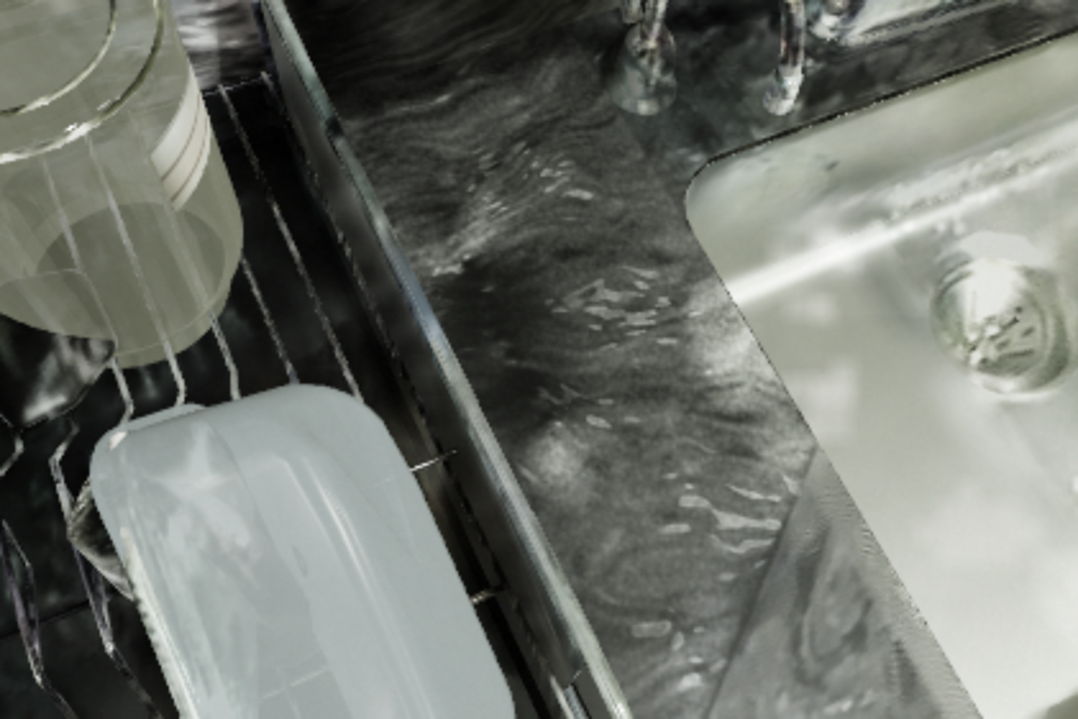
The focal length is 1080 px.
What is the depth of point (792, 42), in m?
0.518
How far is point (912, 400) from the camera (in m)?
0.748
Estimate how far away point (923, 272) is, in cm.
79.5
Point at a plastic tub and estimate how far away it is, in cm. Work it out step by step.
Position in the image: (339, 587)
Edges: (166, 638), (433, 519)
Size in pixels = sqrt((433 - 166)^2 + (638 - 519)^2) = 292 px
Physical size: about 8.8 cm
Depth = focal length * physical size / size in pixels = 1080 * 8.8 / 292 = 32.5 cm
